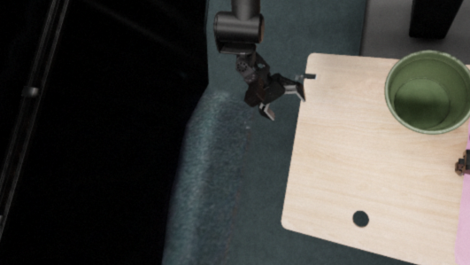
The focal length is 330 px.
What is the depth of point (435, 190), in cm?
95.5
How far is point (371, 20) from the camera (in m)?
1.526
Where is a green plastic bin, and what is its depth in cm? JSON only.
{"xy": [440, 103], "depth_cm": 99.3}
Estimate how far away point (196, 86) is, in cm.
185.8
